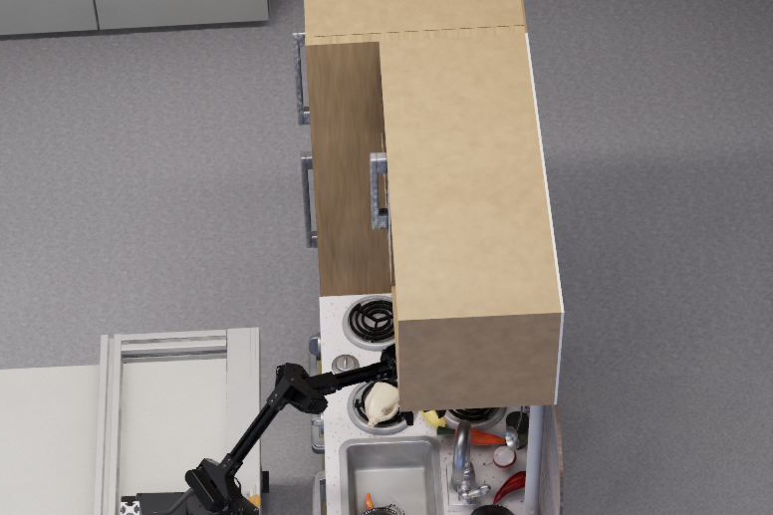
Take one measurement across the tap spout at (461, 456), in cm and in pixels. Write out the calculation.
Real size ~ 11.2 cm
Edge pixels: (460, 482), (463, 420)
Apparent size = sqrt((463 - 460)**2 + (482 - 420)**2) = 62 px
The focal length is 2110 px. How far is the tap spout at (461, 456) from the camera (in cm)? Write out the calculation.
Distance = focal length * real size / apparent size = 2110 * 11.2 / 62 = 381.2 cm
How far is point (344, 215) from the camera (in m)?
4.072
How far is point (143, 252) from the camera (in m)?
5.106
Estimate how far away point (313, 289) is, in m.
5.002
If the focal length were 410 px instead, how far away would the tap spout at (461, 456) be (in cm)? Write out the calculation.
Distance = focal length * real size / apparent size = 410 * 11.2 / 62 = 74.1 cm
